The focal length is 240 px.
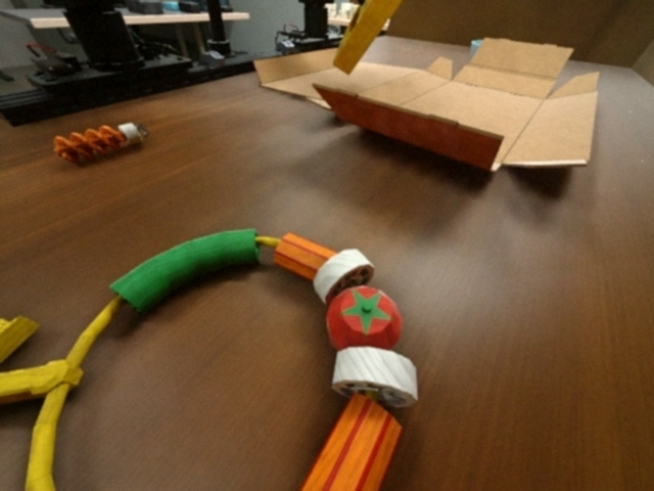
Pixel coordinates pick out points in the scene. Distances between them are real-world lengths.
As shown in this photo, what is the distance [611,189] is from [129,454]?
411 mm

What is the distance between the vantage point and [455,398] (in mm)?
109

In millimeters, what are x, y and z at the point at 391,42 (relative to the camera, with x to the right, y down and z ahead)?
(240, -749, 884)

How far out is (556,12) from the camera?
0.73m

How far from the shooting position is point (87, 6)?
294mm

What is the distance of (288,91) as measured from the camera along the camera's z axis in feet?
1.29

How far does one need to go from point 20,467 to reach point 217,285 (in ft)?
0.30

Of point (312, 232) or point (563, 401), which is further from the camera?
point (312, 232)

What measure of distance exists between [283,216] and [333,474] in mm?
154

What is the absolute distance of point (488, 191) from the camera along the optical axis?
0.23 meters

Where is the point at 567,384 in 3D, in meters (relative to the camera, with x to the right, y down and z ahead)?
(0.116, 0.067, 0.115)

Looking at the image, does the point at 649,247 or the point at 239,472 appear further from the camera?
the point at 649,247

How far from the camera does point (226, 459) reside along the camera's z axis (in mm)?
92

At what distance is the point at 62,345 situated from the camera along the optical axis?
0.387ft

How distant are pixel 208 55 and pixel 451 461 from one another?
1.971 ft

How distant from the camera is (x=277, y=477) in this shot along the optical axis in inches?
3.51

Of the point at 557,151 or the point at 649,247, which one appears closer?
the point at 649,247

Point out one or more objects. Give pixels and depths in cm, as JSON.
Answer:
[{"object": "orange spiral toy", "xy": [62, 150], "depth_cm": 21.9}, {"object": "wheel", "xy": [327, 279], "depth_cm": 11.8}, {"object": "box", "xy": [516, 75], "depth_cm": 48.4}, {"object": "necklace", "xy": [55, 389], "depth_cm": 9.5}]
